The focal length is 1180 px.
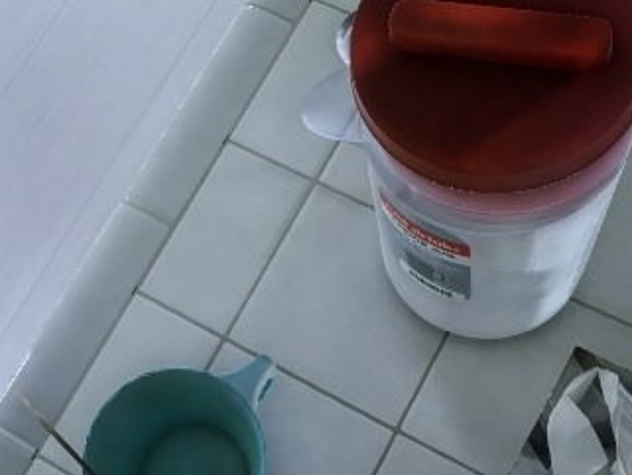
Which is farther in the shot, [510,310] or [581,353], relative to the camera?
[510,310]

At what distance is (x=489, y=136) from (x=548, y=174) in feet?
0.085

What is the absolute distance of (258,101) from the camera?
0.739 metres

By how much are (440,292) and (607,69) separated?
18.4cm

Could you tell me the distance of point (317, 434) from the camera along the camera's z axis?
0.663m

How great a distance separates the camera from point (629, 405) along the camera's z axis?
51.7 centimetres

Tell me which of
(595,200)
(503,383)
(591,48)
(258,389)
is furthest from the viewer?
(503,383)

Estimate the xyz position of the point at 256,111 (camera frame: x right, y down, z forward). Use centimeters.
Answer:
(-3.7, -7.9, 73.7)

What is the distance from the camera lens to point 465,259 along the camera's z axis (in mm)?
545

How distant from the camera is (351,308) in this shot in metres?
0.687

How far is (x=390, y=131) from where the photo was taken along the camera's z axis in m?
0.466

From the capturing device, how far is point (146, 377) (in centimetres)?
61.7

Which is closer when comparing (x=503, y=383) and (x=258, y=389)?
(x=258, y=389)

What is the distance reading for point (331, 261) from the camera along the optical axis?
69.8 cm

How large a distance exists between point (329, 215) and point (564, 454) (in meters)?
0.255

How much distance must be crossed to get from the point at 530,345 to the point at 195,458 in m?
0.196

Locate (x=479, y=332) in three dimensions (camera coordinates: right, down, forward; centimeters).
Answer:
(8.8, 5.1, 65.7)
